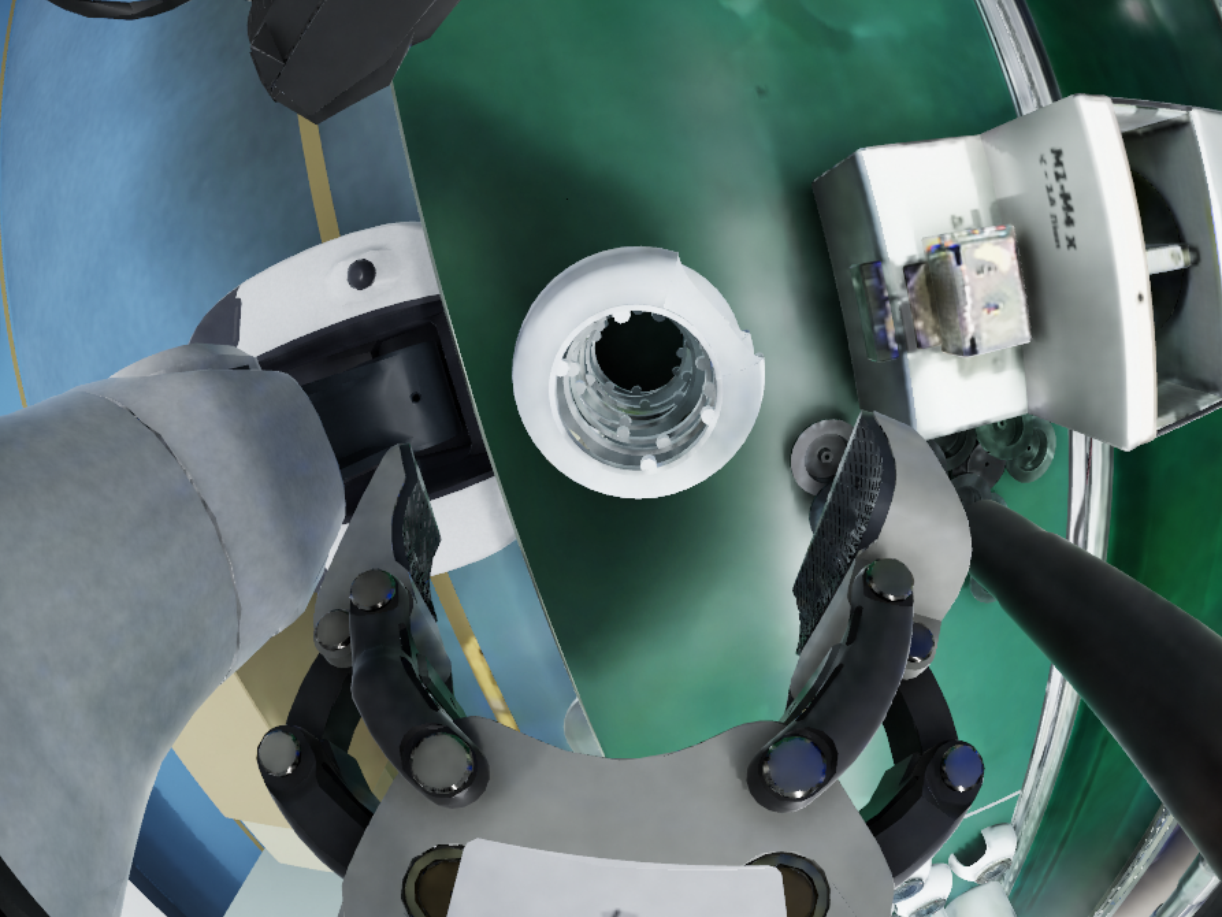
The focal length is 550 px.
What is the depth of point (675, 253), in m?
0.15
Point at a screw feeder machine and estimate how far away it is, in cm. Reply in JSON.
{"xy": [1087, 293], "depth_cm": 14.0}
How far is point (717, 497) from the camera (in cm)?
29.0
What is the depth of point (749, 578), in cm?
30.1
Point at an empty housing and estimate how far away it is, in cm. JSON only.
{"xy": [652, 278], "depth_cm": 13.5}
